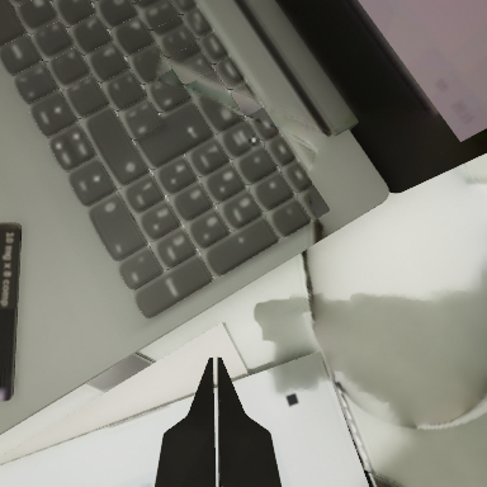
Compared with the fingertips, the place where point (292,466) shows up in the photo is lower.
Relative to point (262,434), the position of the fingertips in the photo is higher.
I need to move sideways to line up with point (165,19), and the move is 0.026 meters left.
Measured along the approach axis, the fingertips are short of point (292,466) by 0.007 meters.
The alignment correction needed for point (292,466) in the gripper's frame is 0.039 meters right and 0.073 meters down.
